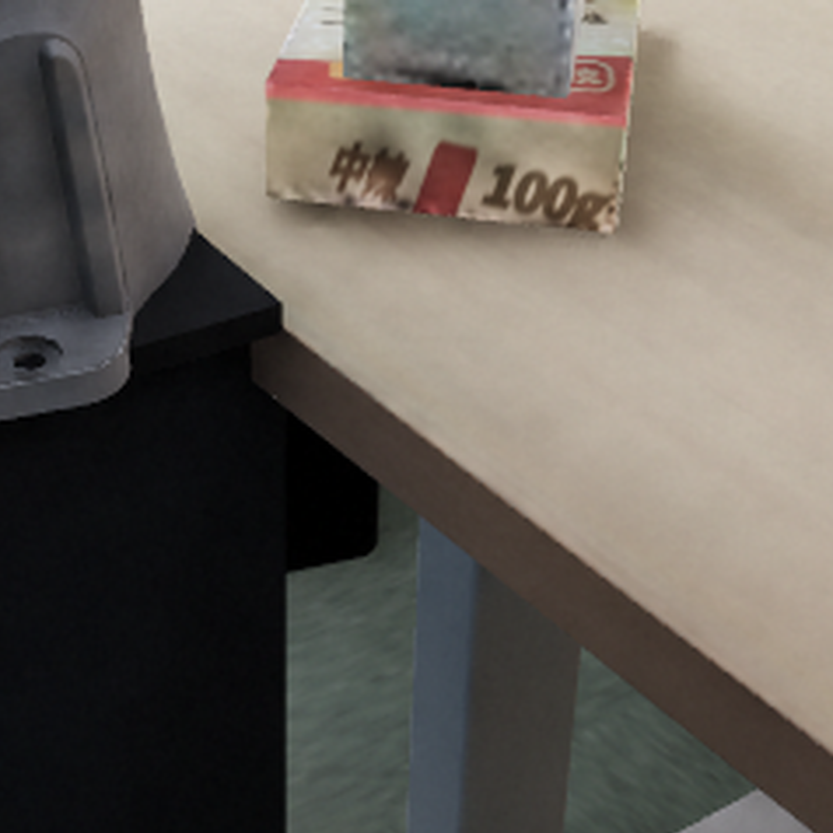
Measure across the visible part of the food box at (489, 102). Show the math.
Physical size ≈ 10.1 cm
Opposite edges: (266, 80), (629, 117)
Size in pixels = √((629 − 266)² + (117 − 80)²) = 365 px
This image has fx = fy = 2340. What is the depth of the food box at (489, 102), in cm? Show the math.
Depth = focal length × physical size / size in pixels = 2340 × 10.1 / 365 = 64.8 cm
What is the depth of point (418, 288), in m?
0.636
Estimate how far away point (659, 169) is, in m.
0.697
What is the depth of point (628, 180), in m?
0.691
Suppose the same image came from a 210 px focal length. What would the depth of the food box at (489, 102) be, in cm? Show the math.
Depth = focal length × physical size / size in pixels = 210 × 10.1 / 365 = 5.8 cm
